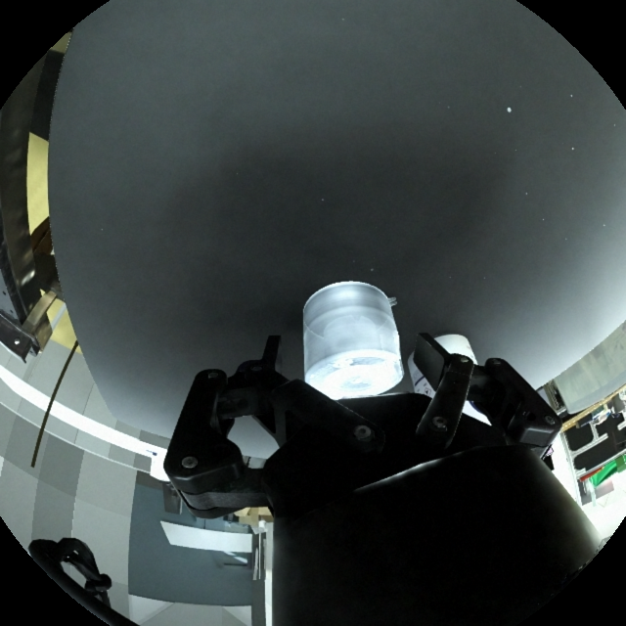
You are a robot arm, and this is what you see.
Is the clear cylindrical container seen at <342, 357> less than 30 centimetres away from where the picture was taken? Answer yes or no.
Yes.
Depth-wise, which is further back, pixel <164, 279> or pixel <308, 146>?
Pixel <164, 279>.
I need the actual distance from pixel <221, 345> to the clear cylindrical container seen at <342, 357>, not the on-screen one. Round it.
12 centimetres.
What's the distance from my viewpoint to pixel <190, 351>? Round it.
21 centimetres.
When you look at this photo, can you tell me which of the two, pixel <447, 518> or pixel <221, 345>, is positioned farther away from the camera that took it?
Pixel <221, 345>.
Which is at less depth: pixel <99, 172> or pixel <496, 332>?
Pixel <99, 172>.
